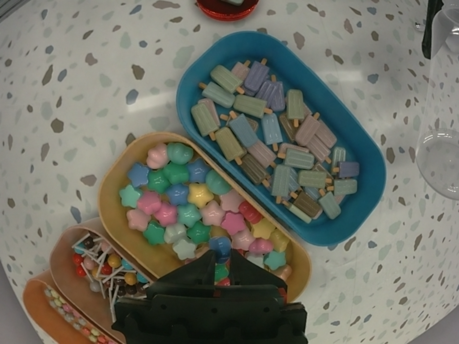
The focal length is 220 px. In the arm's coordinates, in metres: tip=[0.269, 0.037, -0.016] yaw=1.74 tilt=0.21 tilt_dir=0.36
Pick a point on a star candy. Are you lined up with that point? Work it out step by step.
Star candy: at (213, 215)
Spot straight below the gripper: (222, 247)
Error right in the picture ≈ -0.007 m
Error up in the picture ≈ 0.037 m
Picture right, in the arm's axes = (cos(yaw), sin(yaw)) = (cos(1.74), sin(1.74)) = (-0.168, 0.986)
Picture up, in the arm's axes = (-sin(yaw), cos(yaw)) = (-0.986, -0.168)
Move = error right × picture right + error up × picture up = -0.007 × (-0.168, 0.986) + 0.037 × (-0.986, -0.168) = (-0.035, -0.013) m
Target = tip + move = (0.269, 0.037) + (-0.035, -0.013) = (0.234, 0.024) m
Length of the move = √((-0.035)² + (-0.013)²) = 0.037 m
Lined up (within 0.02 m)? 0.037 ≥ 0.02, so no
